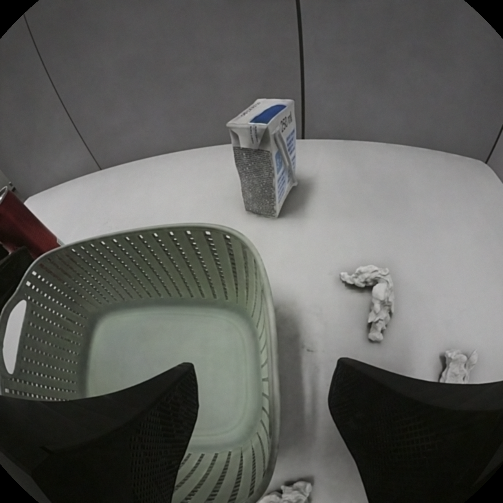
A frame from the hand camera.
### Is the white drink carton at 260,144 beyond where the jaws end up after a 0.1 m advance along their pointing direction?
no

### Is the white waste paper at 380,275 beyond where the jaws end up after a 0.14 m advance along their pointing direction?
no

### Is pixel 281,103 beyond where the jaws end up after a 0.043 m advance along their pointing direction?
yes

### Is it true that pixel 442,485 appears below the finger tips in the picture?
yes

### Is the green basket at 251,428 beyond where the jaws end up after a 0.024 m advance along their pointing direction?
yes

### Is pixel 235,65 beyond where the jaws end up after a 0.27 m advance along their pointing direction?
no

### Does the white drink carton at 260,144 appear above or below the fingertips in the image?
above

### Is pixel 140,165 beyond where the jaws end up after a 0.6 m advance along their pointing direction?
no

